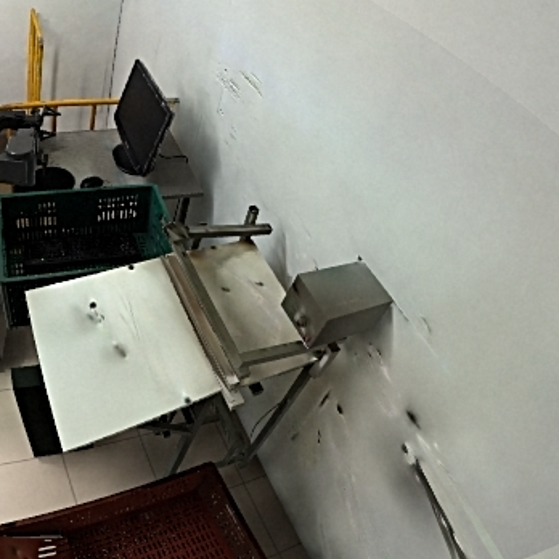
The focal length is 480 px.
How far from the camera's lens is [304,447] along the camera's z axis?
5.614 ft

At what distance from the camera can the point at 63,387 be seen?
104.2 cm

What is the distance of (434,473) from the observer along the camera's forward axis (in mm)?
1167

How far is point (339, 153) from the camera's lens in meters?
1.280

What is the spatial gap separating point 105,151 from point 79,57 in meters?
1.459

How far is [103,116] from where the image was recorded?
3.308 m

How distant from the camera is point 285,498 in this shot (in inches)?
75.22

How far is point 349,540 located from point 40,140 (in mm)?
1948

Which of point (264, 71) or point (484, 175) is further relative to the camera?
point (264, 71)

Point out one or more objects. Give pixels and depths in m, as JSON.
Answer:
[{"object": "green plastic crate", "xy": [148, 227], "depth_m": 1.848}, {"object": "black keyboard", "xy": [79, 251], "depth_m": 1.668}, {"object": "metal-framed workstand", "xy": [148, 326], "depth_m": 1.237}, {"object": "black monitor", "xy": [137, 111], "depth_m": 1.796}]

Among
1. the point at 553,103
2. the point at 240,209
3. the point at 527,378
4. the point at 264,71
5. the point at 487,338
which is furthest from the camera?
the point at 240,209

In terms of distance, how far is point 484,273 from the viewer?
0.959m

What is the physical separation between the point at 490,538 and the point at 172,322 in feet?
3.309

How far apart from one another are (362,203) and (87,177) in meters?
1.097

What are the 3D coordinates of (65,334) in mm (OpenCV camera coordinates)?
(-534, 152, 1134)

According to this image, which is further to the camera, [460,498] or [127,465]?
[127,465]

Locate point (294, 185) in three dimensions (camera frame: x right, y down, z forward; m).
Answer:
(0.049, -0.292, 1.490)

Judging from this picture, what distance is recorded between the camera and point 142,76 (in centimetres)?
176.2
